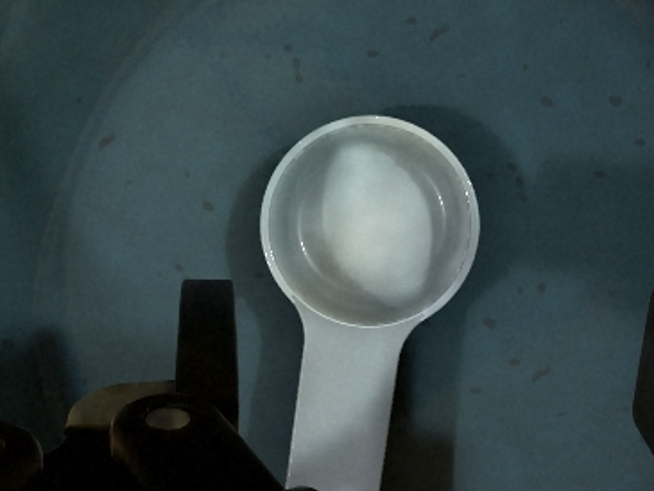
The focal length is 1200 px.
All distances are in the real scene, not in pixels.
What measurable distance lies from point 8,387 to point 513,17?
0.420ft

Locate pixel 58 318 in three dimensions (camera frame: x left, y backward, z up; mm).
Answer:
(58, -256, -16)

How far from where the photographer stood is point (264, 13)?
243 millimetres

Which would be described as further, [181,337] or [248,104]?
[248,104]

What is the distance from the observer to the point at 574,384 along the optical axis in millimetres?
250

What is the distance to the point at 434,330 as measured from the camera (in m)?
0.251

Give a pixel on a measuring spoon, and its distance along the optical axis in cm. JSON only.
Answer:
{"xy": [362, 258], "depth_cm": 24.5}

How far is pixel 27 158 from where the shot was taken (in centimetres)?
24.2

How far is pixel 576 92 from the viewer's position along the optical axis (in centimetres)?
24.1

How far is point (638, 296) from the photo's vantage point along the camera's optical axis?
246 millimetres

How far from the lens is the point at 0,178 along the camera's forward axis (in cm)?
23.8

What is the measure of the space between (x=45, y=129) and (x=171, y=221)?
0.106 feet

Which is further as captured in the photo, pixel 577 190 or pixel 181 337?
pixel 577 190

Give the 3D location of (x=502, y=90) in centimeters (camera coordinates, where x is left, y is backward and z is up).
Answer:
(-3.5, -24.2, 3.1)

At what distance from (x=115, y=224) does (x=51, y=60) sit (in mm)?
39

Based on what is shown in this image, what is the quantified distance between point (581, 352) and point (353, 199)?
2.21 inches

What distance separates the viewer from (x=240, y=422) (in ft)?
0.846

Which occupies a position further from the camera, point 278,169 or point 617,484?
point 617,484
